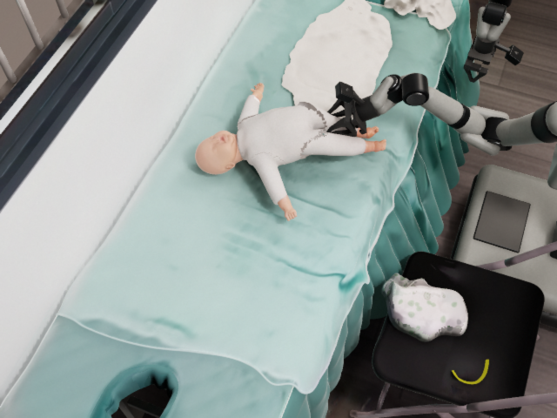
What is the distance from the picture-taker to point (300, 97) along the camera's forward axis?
6.291 ft

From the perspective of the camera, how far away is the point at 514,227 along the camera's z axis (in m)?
2.21

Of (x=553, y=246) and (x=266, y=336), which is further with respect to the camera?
(x=553, y=246)

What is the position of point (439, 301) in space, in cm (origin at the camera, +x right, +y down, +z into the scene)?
(42.7, 24.7, 179.7)

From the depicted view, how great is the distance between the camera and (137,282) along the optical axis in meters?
1.62

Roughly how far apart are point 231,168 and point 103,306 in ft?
1.62

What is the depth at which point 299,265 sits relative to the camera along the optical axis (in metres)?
1.64

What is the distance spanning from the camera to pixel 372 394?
6.980 feet

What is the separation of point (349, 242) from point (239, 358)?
40.1 centimetres

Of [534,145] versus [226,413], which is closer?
[226,413]

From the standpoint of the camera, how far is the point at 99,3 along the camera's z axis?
1472 millimetres

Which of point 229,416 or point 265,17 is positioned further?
point 265,17

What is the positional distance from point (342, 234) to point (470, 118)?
1.454 ft

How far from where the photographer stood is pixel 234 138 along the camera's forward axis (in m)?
1.73

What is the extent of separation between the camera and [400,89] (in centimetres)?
167.1

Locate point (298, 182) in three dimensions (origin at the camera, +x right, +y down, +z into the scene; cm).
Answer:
(5.4, -7.0, 177.3)

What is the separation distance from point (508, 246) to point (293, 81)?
881 mm
